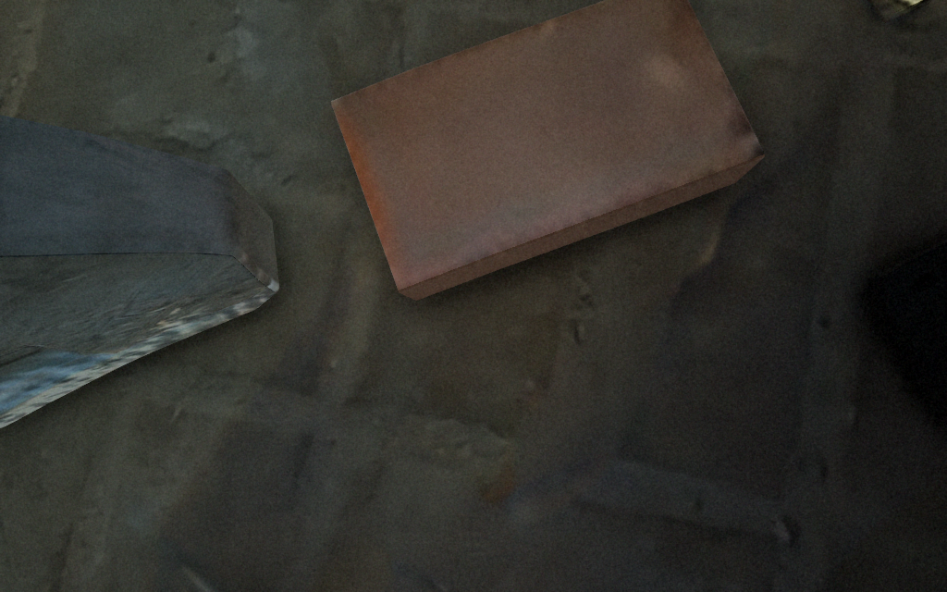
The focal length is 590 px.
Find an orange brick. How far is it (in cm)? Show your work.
Location: (559, 92)
Edges: (366, 202), (724, 70)
Size in pixels = sqrt((724 - 366)**2 + (202 - 70)**2) = 382 px
Real size ~ 14.6 cm
Depth = focal length * real size / size in pixels = 590 * 14.6 / 382 = 22.5 cm
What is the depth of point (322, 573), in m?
0.27
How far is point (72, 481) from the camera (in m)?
0.29
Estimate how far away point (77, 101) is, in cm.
31.2
